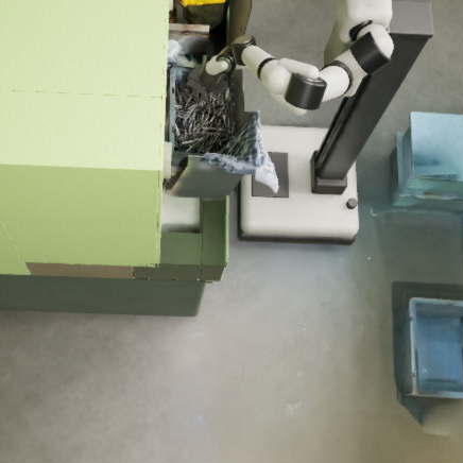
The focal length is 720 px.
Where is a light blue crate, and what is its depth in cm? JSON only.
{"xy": [461, 140], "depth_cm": 283.3}
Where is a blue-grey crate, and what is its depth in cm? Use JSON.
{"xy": [432, 357], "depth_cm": 289.2}
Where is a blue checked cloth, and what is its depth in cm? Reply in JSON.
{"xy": [264, 171], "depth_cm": 190.8}
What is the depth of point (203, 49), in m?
2.137
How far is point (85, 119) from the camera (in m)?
1.532
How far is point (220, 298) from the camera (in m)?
2.932
